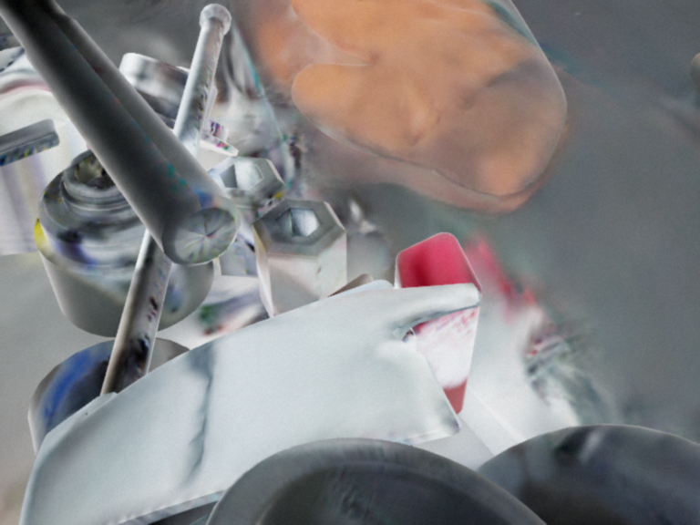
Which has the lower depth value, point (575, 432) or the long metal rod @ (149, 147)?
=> The long metal rod @ (149, 147).
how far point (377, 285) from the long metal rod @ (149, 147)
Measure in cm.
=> Approx. 7.8 centimeters.
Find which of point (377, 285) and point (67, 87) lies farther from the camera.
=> Point (377, 285).
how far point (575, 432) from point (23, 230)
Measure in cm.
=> Approx. 16.2 centimeters.
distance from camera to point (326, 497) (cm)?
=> Approx. 8.3 centimeters.
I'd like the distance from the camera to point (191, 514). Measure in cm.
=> Approx. 12.7 centimeters.
